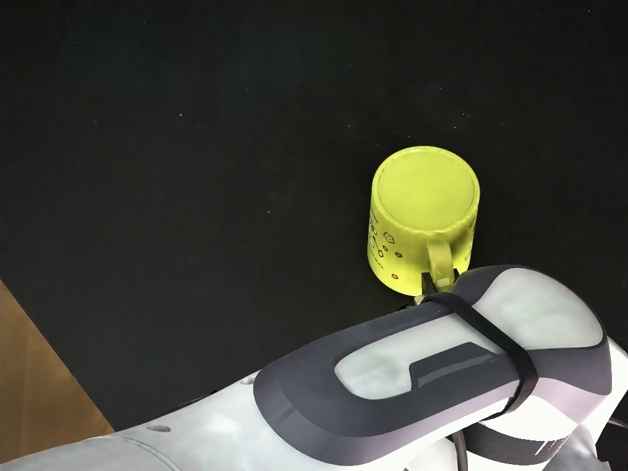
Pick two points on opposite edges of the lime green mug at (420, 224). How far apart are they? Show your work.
Real size: about 12.4 cm
Edges: (410, 295), (432, 146)
Size in pixels = sqrt((432 - 410)^2 + (295 - 146)^2) = 151 px
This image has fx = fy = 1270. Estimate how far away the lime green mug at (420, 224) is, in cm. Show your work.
Distance from the camera = focal length * real size / size in pixels = 1270 * 12.4 / 151 = 104.3 cm
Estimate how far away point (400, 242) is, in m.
0.984
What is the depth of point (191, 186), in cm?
109.7
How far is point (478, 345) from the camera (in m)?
0.603
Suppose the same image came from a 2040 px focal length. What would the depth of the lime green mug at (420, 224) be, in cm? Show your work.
Distance from the camera = focal length * real size / size in pixels = 2040 * 12.4 / 151 = 167.5 cm
